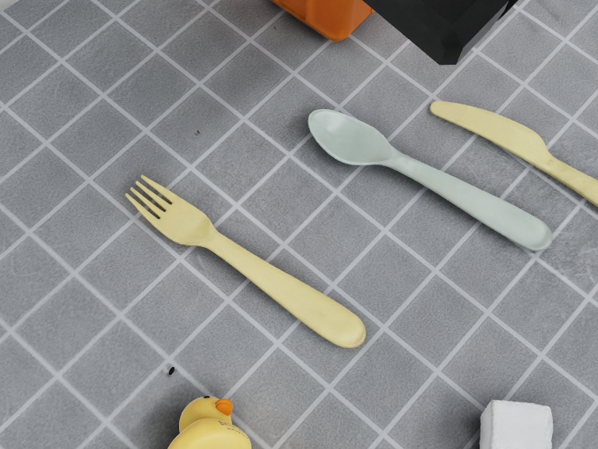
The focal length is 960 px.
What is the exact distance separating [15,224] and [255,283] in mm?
147

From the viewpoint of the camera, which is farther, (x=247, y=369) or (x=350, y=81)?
(x=350, y=81)

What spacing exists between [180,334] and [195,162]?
11.1 cm

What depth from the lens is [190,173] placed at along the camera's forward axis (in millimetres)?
586

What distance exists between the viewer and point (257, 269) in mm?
551

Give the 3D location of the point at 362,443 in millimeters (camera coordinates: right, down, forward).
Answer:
(34, 118, 516)

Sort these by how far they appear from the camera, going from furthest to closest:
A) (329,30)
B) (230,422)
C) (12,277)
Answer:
(329,30)
(12,277)
(230,422)

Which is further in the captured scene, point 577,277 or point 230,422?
point 577,277

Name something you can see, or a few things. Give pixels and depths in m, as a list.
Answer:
- green spoon (354, 140): 0.596 m
- yellow fork (300, 295): 0.546 m
- yellow knife (533, 145): 0.595 m

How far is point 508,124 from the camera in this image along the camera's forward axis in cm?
60.1

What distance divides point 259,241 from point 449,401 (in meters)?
0.14

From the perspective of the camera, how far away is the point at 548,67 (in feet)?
2.06

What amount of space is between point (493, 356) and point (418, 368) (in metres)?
0.04

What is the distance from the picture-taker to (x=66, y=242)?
0.56m

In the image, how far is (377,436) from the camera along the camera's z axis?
1.700 feet

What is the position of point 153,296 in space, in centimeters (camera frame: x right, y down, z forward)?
(-8.3, 4.1, 55.1)

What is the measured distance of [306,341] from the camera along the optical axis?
1.776 feet

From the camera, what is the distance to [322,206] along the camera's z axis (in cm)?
57.8
